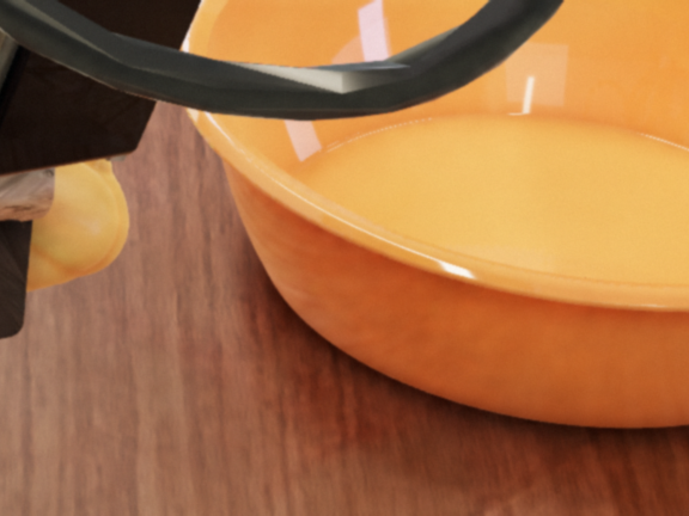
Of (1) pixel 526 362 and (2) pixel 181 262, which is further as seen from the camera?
(2) pixel 181 262

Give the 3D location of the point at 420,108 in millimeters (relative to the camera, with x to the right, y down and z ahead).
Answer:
(16, -32, 776)

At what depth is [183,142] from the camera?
762 millimetres

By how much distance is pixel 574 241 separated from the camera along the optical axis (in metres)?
0.739

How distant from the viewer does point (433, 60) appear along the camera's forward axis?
0.369 m

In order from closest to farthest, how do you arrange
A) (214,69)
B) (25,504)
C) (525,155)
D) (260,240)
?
(214,69) → (25,504) → (260,240) → (525,155)

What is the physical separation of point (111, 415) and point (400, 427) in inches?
2.11

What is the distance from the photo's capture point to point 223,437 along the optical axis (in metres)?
0.667

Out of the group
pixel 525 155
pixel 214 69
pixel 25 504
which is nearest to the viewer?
pixel 214 69

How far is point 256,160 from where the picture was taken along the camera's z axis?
2.195ft

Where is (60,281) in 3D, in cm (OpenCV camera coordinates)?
(-4.6, 0.4, 59.2)

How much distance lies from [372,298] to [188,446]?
43 mm

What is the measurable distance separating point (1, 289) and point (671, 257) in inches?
8.03

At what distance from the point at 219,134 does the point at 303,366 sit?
1.90 inches

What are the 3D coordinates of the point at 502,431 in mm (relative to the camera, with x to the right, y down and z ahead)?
(29, 32, 678)

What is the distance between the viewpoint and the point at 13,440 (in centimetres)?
65.9

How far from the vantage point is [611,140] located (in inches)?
30.67

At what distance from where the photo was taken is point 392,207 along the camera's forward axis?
74.4 centimetres

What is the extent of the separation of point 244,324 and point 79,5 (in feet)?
0.676

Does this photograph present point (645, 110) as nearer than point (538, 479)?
No

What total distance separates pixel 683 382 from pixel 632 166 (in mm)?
111

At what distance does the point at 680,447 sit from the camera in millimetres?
680

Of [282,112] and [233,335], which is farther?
[233,335]
